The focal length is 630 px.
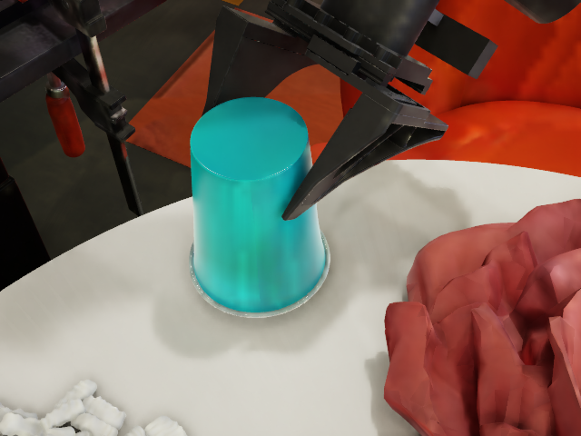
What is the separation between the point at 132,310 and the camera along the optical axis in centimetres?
41.4

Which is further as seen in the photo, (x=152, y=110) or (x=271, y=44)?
(x=152, y=110)

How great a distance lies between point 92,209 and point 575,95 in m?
0.99

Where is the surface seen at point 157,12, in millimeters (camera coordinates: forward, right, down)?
(1828, -388, -600)

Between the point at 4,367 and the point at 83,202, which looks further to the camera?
the point at 83,202

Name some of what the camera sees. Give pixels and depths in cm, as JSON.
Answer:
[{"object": "blue plastic cup", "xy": [265, 264], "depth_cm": 36.7}]

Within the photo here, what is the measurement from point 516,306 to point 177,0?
1724mm

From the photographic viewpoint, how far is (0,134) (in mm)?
1498

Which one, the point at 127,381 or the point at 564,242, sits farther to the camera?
the point at 564,242

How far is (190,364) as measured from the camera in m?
0.39

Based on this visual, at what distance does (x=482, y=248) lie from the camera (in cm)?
41.7

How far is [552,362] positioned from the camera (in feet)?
1.07

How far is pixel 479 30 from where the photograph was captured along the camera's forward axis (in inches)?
37.60

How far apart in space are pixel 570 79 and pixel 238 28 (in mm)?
859

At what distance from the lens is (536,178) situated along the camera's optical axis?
20.06 inches

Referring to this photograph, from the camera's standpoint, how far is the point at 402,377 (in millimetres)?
350

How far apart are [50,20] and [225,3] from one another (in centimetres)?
150.3

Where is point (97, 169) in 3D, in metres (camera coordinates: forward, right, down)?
(1.454, -0.448, -0.113)
